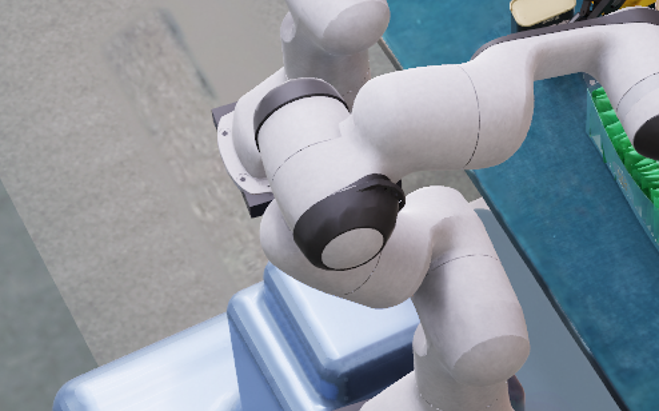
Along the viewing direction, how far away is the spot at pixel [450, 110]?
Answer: 2.92 meters
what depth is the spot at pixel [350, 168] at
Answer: 2.92 meters
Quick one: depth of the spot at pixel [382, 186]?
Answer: 2.91 meters
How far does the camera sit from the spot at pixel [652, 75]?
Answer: 3.06 meters
